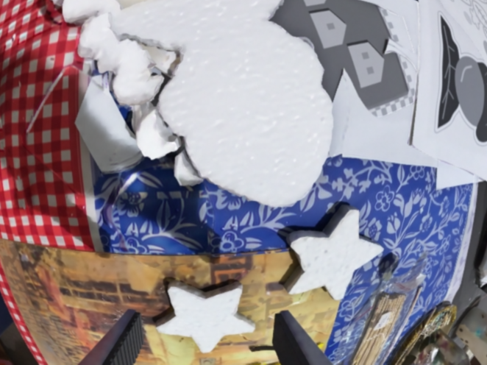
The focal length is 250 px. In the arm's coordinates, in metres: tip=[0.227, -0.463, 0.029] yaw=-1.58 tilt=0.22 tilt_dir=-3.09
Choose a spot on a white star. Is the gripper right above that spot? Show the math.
White star: at (217, 306)
Where the gripper would land: (207, 273)
Offset right in the picture ~ 0.006 m
Offset up in the picture ~ -0.024 m
Picture right, in the arm's axes = (cos(yaw), sin(yaw)) = (cos(-1.58), sin(-1.58)) = (-0.009, -1.000)
Picture up, in the arm's axes = (-sin(yaw), cos(yaw)) = (1.000, -0.009)
Move = offset right * picture right + offset up * picture up = 0.006 * (-0.009, -1.000) + (-0.024) * (1.000, -0.009) = (-0.024, -0.006) m
Goal = tip + move = (0.227, -0.463) + (-0.024, -0.006) = (0.203, -0.469) m
Length of the move = sqrt((-0.024)**2 + (-0.006)**2) = 0.025 m
Lined up (within 0.02 m)? 0.025 >= 0.02, so no
